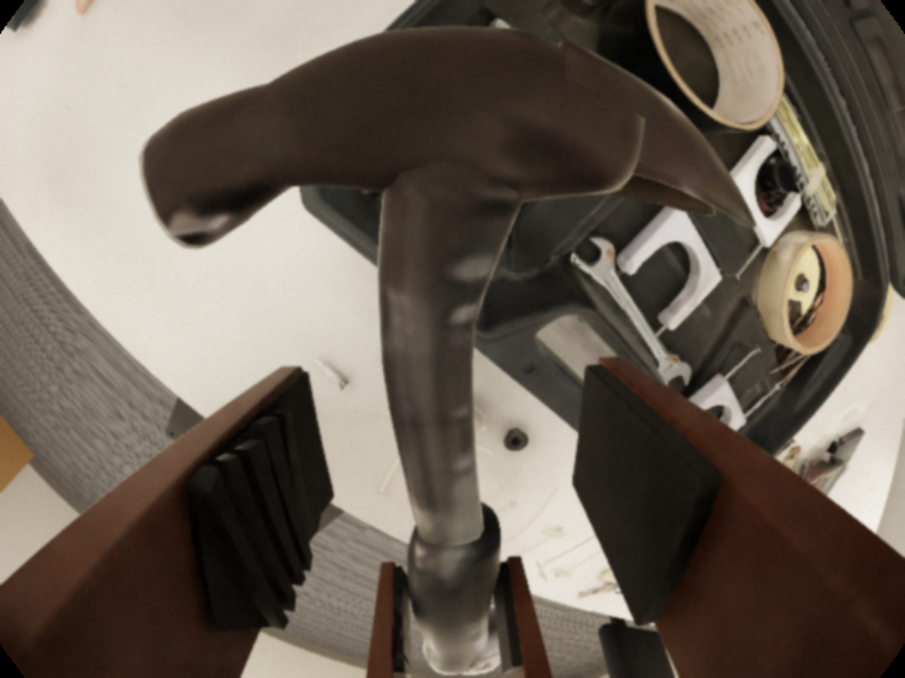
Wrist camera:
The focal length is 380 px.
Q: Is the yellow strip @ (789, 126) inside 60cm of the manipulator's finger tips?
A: yes
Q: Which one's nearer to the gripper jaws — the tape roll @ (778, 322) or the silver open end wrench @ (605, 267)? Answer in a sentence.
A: The silver open end wrench is the closer one.
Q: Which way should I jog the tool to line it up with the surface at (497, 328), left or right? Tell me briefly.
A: Right!
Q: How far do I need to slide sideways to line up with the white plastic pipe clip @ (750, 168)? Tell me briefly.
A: Maybe 17.7cm right.
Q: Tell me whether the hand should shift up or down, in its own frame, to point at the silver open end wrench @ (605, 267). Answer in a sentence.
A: Go up.
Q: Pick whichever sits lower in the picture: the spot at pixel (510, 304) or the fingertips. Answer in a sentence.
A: In the picture, the fingertips appear lower than the spot at pixel (510, 304).
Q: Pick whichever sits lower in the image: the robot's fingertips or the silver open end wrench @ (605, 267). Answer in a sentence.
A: The robot's fingertips are lower in the image.
